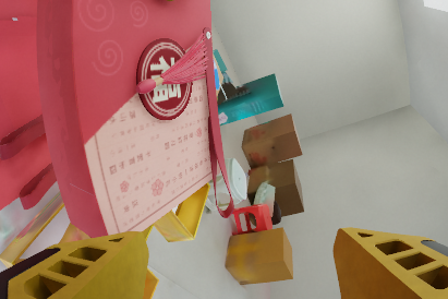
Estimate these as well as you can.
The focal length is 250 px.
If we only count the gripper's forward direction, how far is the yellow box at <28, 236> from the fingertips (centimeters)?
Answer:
About 5 cm
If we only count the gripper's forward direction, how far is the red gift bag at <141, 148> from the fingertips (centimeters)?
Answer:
About 6 cm
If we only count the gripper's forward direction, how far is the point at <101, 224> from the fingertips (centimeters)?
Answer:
About 2 cm
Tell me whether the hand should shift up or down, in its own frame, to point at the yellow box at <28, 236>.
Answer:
Down
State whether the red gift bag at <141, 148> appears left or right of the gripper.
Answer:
Left
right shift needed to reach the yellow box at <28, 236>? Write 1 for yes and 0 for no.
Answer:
0
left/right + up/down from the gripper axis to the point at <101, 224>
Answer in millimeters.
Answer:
75 mm to the left, 16 mm down
